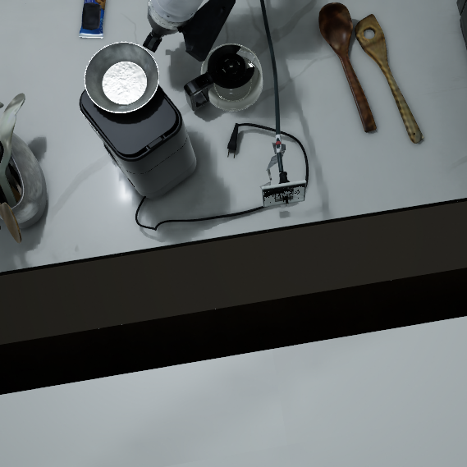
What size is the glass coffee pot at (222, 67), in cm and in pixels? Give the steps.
True size: about 13.6 cm
Edges: (196, 77), (262, 77)
Apparent size = 262 - 196 = 66 px
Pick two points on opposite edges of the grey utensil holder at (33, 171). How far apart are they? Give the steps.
True size: about 15.9 cm
Edges: (28, 147), (28, 226)
Apparent size = 226 - 147 = 79 px
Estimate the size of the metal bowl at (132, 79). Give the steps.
True size: about 13.5 cm
Edges: (95, 104), (148, 51)
Apparent size = sqrt((148 - 95)^2 + (104 - 51)^2) = 75 px
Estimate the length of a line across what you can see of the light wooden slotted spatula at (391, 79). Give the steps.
True size: about 29.7 cm
Edges: (361, 19), (421, 139)
Apparent size = sqrt((421 - 361)^2 + (139 - 19)^2) = 134 px
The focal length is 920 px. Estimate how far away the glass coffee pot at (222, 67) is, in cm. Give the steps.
Distance from the camera = focal length * true size / apparent size = 920 * 13.6 / 66 = 189.6 cm
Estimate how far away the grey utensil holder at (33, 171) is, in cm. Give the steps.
Distance from the camera = focal length * true size / apparent size = 920 * 15.9 / 79 = 185.2 cm
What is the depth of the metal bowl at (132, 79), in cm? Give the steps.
Distance from the camera = focal length * true size / apparent size = 920 * 13.5 / 75 = 165.6 cm
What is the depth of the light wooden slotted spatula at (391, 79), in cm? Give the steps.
Distance from the camera = focal length * true size / apparent size = 920 * 29.7 / 134 = 203.9 cm
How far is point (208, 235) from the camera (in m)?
1.863
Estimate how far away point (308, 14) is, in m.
1.978
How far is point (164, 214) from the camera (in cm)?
187.1
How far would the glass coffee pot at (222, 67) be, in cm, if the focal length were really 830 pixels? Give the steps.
Distance from the camera = focal length * true size / apparent size = 830 * 13.6 / 66 = 171.0 cm
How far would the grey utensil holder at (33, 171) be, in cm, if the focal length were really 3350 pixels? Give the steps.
Distance from the camera = focal length * true size / apparent size = 3350 * 15.9 / 79 = 674.2 cm
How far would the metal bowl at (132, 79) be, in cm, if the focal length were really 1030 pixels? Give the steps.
Distance from the camera = focal length * true size / apparent size = 1030 * 13.5 / 75 = 185.4 cm
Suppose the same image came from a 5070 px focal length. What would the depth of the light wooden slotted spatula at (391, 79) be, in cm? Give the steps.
Distance from the camera = focal length * true size / apparent size = 5070 * 29.7 / 134 = 1123.7 cm
